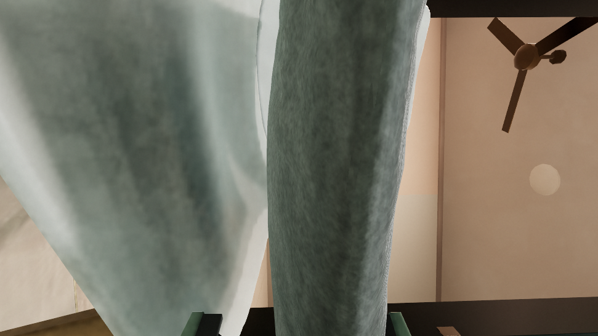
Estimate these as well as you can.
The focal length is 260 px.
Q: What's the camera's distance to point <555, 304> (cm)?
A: 76.4 centimetres.
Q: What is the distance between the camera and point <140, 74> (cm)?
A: 14.3 centimetres.
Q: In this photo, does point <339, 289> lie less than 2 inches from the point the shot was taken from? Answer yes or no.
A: No.
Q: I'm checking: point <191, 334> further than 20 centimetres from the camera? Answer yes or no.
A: No.
